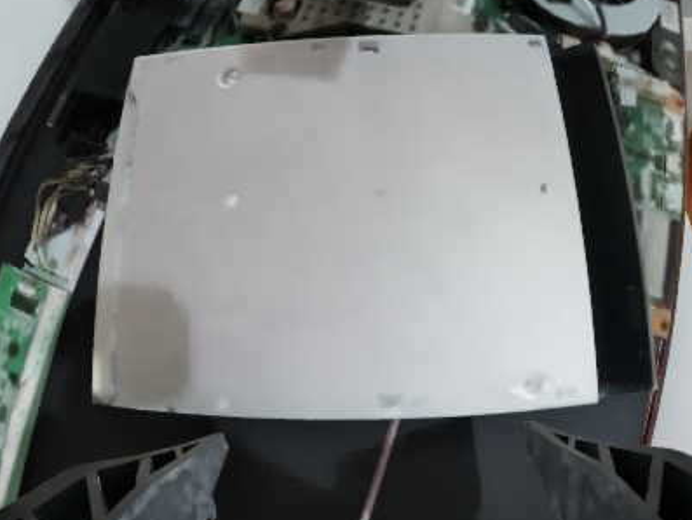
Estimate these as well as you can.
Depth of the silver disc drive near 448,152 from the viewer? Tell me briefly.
Looks like 127 mm.
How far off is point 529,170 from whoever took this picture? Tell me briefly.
About 124 mm.
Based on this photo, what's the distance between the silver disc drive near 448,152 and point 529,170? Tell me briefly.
They're about 21 mm apart.
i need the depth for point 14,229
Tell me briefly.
It's roughly 160 mm from the lens.
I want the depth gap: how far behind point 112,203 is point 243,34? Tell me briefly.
Point 243,34 is 30 mm farther back.
